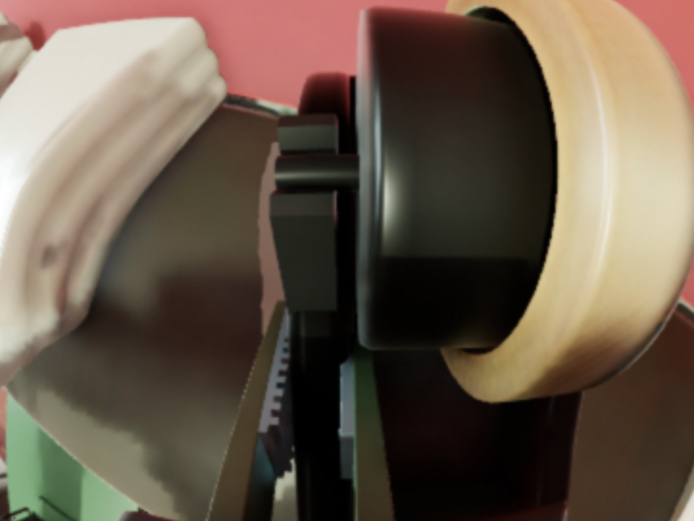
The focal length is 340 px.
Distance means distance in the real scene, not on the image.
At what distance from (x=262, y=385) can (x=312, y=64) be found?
29.3cm

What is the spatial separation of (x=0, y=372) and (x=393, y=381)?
0.333 metres

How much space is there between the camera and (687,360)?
266 mm

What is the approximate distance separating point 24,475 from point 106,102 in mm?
1024

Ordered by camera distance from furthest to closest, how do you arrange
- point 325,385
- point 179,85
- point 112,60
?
1. point 179,85
2. point 112,60
3. point 325,385

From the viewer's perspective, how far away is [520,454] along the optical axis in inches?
3.59

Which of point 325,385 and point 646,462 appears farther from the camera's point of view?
point 646,462

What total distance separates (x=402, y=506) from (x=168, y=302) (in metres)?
0.268

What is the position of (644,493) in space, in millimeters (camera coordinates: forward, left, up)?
(222, -361, -266)

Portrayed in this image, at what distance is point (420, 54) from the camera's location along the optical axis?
0.126 ft

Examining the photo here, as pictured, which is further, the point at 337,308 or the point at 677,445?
the point at 677,445

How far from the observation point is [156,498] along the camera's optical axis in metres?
0.264

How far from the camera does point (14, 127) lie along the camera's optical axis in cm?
20.8

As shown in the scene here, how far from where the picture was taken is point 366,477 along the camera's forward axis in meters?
0.054

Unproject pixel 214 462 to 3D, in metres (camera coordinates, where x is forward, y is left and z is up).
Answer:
(0.254, 0.122, -0.181)

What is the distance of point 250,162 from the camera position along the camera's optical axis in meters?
0.320

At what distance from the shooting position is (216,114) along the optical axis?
0.348 meters

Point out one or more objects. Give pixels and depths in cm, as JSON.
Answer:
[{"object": "beige tape roll", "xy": [604, 181], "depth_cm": 2.6}]
